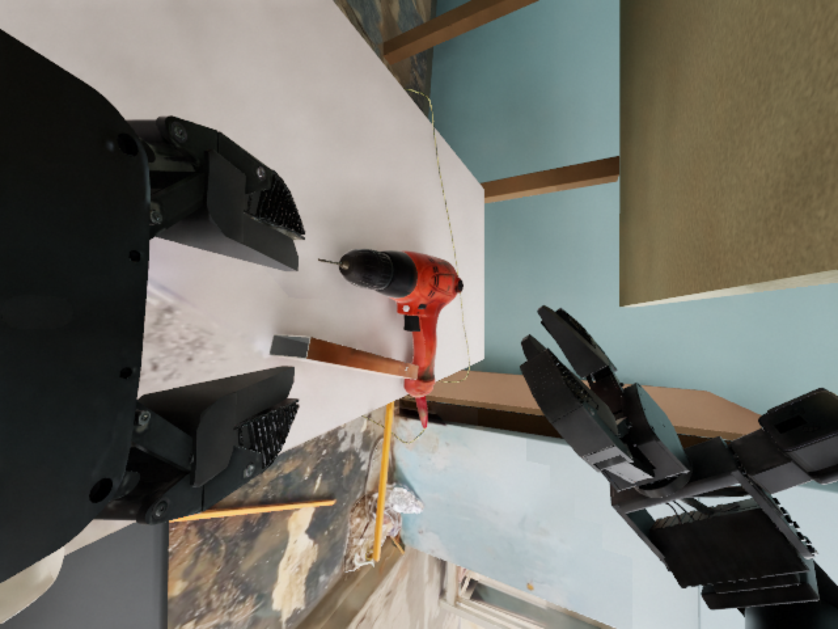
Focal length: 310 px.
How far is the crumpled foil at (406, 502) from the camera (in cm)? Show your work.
Actual size ≈ 15.9 cm
Edge pixels: (389, 494), (422, 510)
Size in the image = √((422 − 389)² + (510 − 494)²) = 37 px
Distance from the camera = focal length × actual size ÷ size in the image = 310 × 15.9 ÷ 37 = 133.2 cm
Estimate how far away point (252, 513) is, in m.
0.819
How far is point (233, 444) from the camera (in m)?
0.117
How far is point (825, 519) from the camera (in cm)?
82.6
